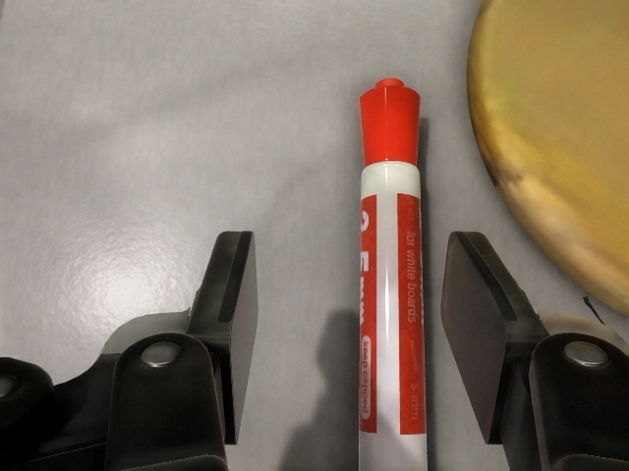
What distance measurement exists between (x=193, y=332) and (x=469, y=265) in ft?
0.162

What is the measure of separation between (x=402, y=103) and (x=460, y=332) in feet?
0.269

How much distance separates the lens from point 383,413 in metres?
0.143

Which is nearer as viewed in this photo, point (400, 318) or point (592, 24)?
point (400, 318)

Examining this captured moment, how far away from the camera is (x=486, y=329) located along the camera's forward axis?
8.9 cm

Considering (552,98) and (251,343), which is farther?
(552,98)

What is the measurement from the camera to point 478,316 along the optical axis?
93 millimetres

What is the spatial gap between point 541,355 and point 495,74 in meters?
0.119

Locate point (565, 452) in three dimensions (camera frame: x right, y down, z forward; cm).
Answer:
(2.5, 2.2, 5.6)

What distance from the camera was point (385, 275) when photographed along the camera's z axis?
15.2 centimetres

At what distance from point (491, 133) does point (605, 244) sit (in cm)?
4.5

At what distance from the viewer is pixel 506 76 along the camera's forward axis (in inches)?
6.64

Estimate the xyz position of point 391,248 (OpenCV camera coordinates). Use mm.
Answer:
(21, 4, 153)

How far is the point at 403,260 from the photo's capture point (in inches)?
6.00

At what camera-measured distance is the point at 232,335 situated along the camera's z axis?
3.24 inches

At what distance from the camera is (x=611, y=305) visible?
0.163m

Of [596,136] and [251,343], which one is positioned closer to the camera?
[251,343]

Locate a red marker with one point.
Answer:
[400, 248]
